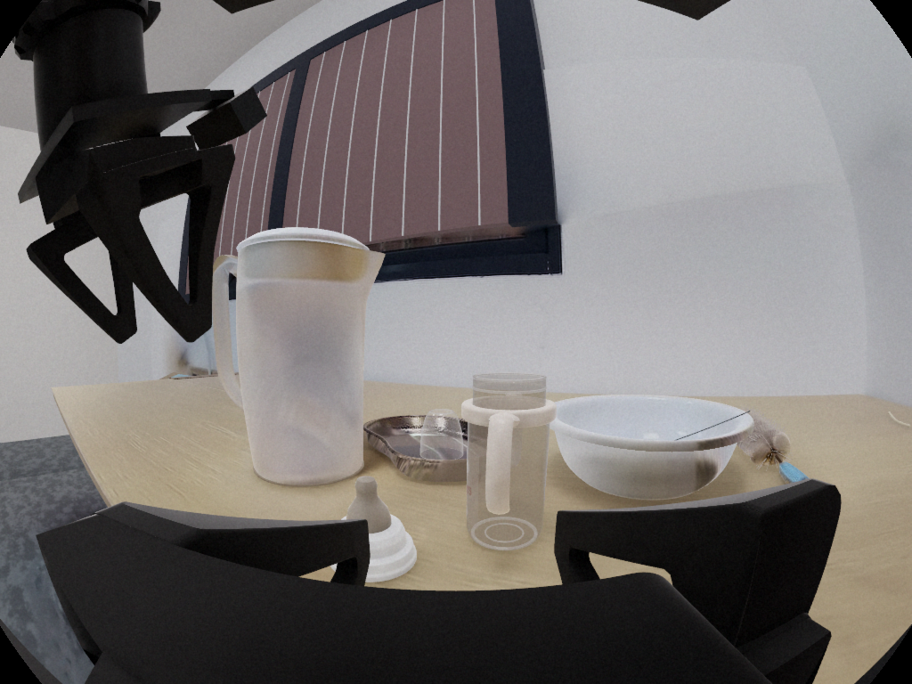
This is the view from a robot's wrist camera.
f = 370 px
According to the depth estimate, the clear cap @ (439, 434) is 0.36m from the camera.
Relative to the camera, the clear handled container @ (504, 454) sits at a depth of 0.16m.
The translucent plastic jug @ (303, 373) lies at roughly 0.27m from the camera.
